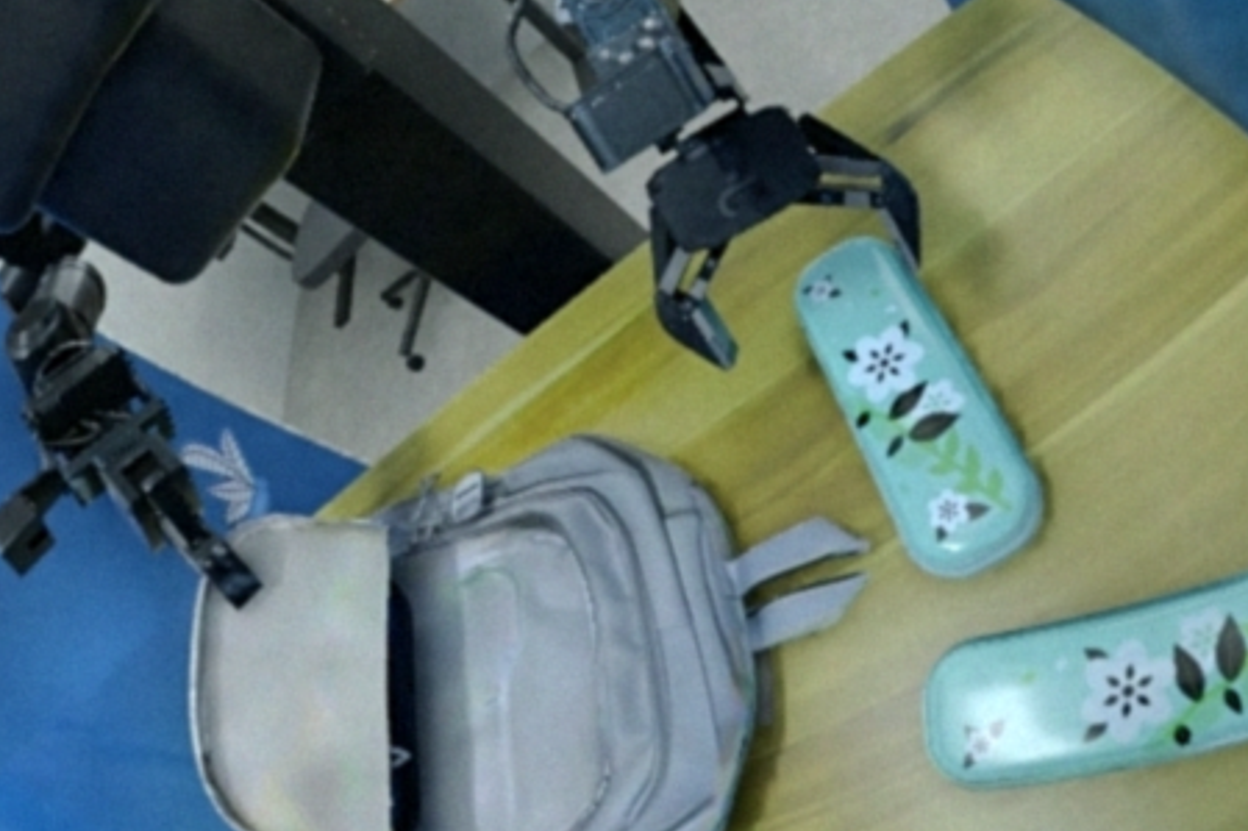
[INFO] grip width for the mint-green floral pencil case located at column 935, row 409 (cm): 7.6
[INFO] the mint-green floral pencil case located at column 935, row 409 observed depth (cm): 37.2
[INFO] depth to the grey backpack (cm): 38.6
